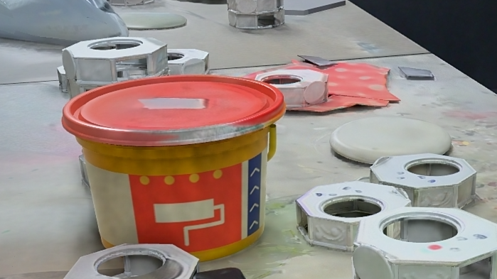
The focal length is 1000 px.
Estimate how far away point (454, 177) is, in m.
1.151
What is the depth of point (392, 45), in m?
2.004
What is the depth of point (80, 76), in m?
1.181
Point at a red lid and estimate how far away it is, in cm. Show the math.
Location: (178, 102)
Edge pixels: (62, 116), (285, 104)
Apparent span = sqrt((285 - 62)**2 + (116 - 104)**2) = 223 px
Physical span ~ 21.8 cm
Depth = focal length * physical span / apparent span = 1000 * 21.8 / 223 = 97.8 cm
